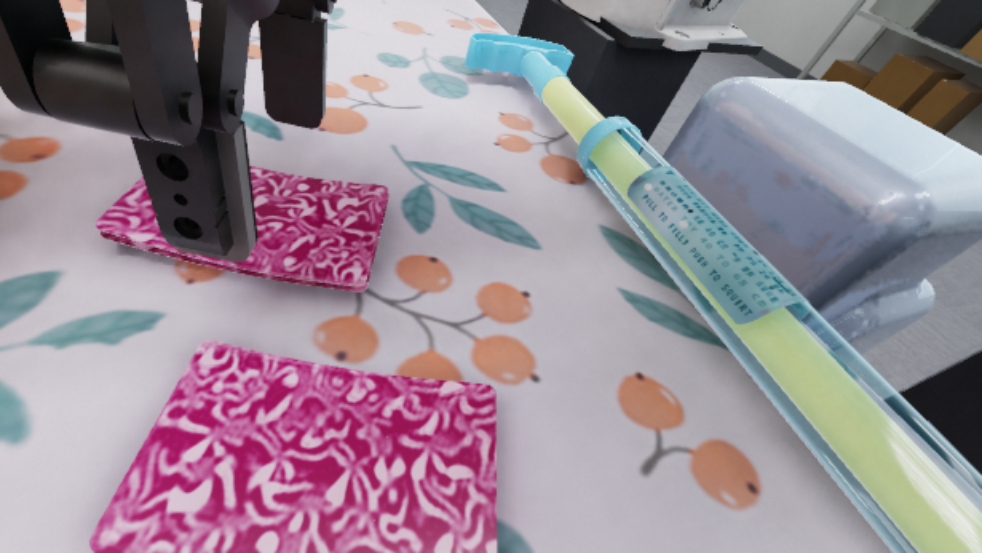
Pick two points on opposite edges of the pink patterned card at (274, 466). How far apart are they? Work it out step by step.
True span ≈ 8.7 cm
Endpoints: (142, 445), (496, 502)
Apparent span = √((496 − 142)² + (502 − 445)²) = 359 px
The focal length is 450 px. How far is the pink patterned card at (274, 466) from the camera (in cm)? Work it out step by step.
Distance = focal length × true span ÷ apparent span = 450 × 8.7 ÷ 359 = 10.9 cm
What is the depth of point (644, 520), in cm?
12.5
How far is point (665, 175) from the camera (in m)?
0.193
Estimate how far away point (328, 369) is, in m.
0.132
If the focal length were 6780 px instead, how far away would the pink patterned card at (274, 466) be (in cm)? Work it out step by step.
Distance = focal length × true span ÷ apparent span = 6780 × 8.7 ÷ 359 = 164.3 cm
